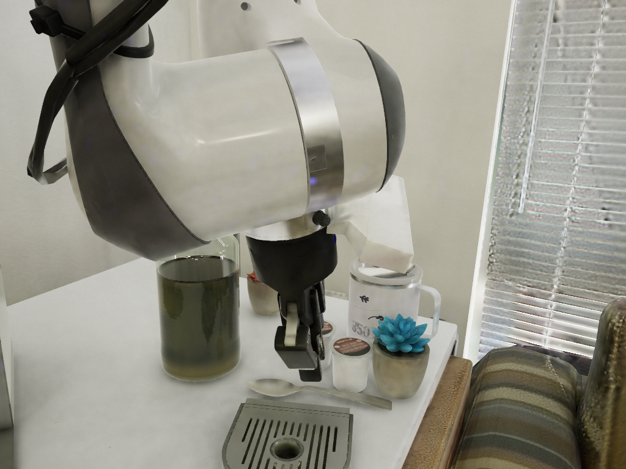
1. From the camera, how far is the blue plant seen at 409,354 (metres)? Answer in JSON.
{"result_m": 0.506}
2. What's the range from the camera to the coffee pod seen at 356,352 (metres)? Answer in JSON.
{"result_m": 0.516}
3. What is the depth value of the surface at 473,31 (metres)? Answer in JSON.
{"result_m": 0.946}
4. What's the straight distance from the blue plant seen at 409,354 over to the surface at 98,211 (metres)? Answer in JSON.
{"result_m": 0.371}
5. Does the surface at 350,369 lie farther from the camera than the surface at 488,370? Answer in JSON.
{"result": false}
